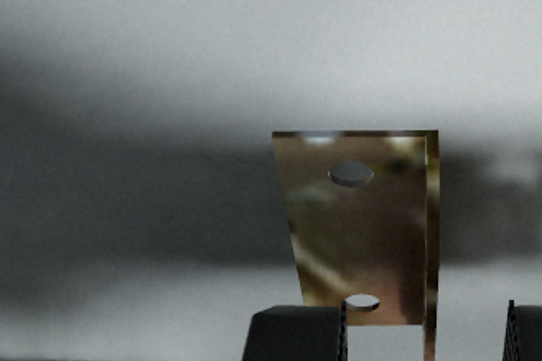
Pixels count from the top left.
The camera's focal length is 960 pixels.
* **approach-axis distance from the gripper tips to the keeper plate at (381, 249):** 0.7 inches.
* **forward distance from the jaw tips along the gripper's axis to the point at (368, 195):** 0.6 inches.
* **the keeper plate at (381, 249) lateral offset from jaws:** 0.2 inches to the left.
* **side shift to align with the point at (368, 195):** 0.2 inches to the left.
